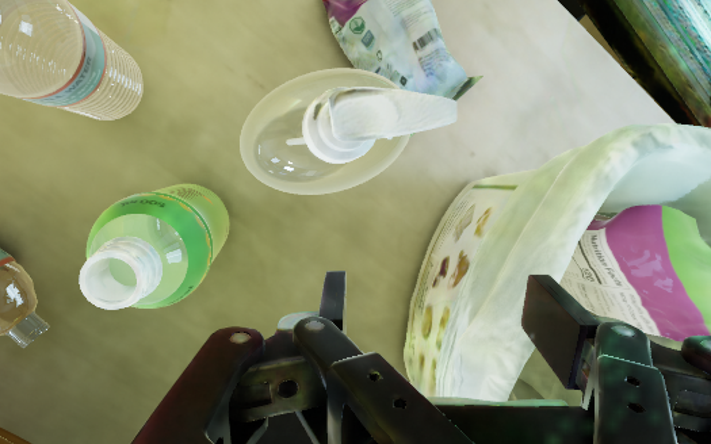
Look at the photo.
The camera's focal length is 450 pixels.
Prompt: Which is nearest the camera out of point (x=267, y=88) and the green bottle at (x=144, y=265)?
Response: The green bottle at (x=144, y=265).

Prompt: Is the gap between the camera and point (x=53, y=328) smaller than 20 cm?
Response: No.

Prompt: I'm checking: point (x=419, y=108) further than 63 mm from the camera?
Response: Yes.

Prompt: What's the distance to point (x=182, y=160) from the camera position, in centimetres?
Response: 38.7 cm.

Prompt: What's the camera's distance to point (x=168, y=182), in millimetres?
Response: 387 mm.

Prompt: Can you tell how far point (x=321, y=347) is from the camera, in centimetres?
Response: 10.6 cm.

